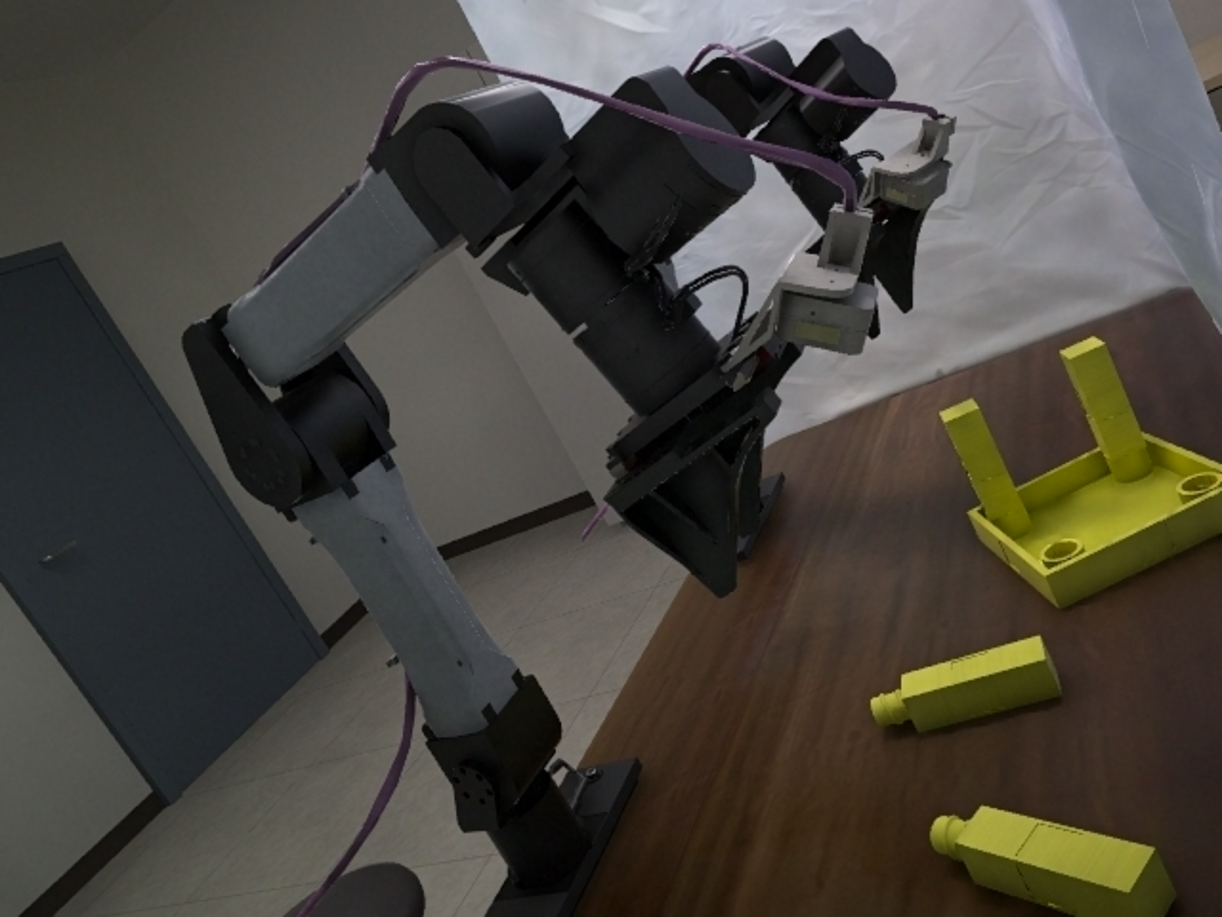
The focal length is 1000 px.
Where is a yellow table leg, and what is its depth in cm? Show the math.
Location: (963, 684)
Edges: (874, 715), (1053, 664)
Size in the image = √((1053 - 874)² + (715 - 664)²) = 186 px
Actual size ≈ 12.6 cm
Distance = focal length · actual size / size in the image = 1000 · 12.6 / 186 = 67.7 cm
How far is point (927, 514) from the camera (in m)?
1.010
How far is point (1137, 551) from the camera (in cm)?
74.0
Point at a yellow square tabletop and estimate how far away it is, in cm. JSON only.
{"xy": [1127, 509], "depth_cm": 82.1}
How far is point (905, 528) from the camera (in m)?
1.007
